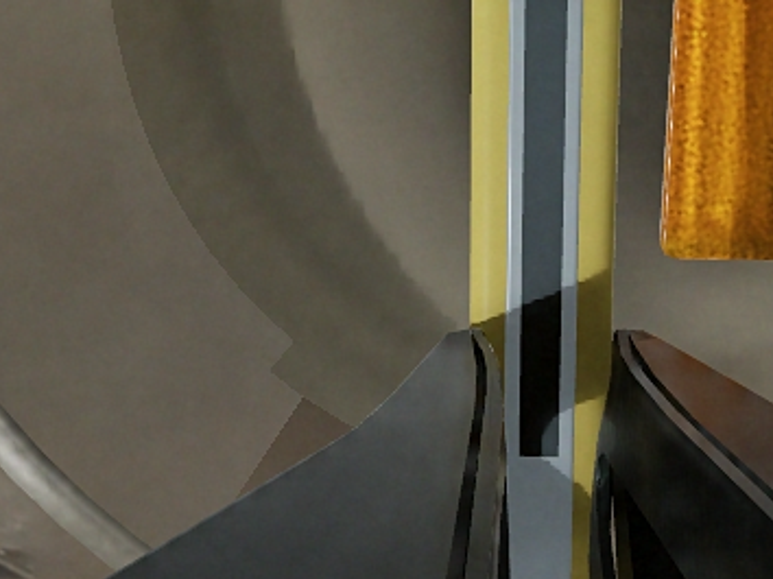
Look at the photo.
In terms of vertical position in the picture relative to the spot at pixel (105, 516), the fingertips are further up.
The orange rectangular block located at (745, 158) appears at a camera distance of 14.3 centimetres.
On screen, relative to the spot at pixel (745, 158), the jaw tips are lower.
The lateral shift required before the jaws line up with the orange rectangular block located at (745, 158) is 3.1 centimetres right.
